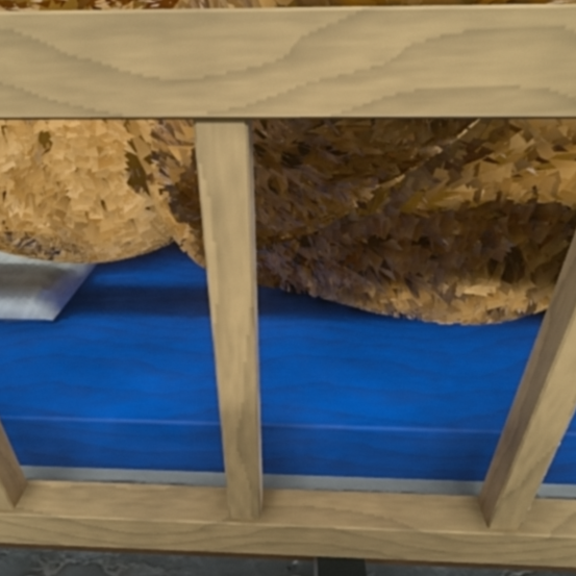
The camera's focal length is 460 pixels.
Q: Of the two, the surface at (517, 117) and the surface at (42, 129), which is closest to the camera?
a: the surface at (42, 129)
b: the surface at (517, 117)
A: b
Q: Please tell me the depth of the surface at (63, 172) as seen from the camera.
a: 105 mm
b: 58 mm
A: a
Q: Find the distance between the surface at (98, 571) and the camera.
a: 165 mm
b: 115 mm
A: a
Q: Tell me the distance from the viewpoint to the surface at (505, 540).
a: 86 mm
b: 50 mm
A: a
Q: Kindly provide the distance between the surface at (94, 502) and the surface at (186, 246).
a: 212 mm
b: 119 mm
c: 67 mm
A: c
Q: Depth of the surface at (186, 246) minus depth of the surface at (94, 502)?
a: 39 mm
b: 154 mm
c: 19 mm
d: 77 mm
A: a
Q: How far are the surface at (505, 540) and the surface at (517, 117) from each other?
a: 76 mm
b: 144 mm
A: a
